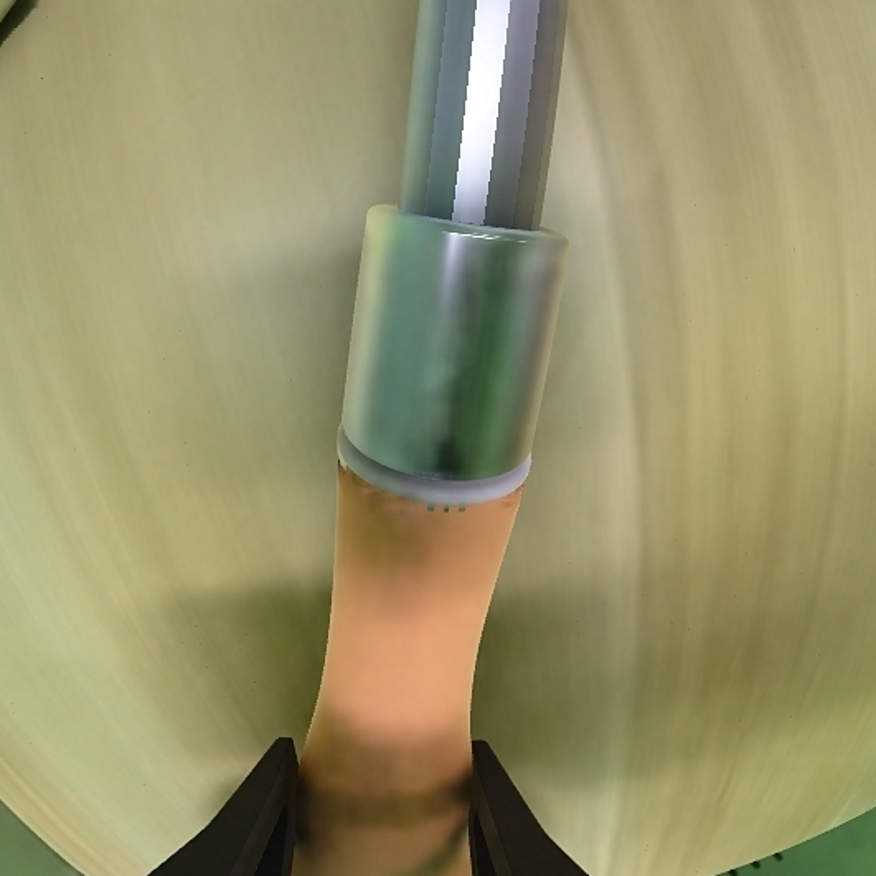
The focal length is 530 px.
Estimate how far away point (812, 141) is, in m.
0.07
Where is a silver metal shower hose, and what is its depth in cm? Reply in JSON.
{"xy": [461, 150], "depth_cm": 4.1}
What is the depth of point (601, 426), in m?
0.10
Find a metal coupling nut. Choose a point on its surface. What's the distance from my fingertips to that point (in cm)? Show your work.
Where the fingertips would meet: pixel (381, 756), depth ≈ 10.6 cm
Metal coupling nut: pixel (418, 340), depth ≈ 4.8 cm
Forward = object depth - fingertip depth = 4.8 - 10.6 = -5.8 cm
Right of the fingertips ≈ 0.6 cm
Down from the fingertips ≈ -7.4 cm
Distance = sqrt(forward^2 + right^2 + down^2) = sqrt((-5.8)^2 + 0.6^2 + (-7.4)^2) = 9.4 cm
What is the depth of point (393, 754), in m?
0.08
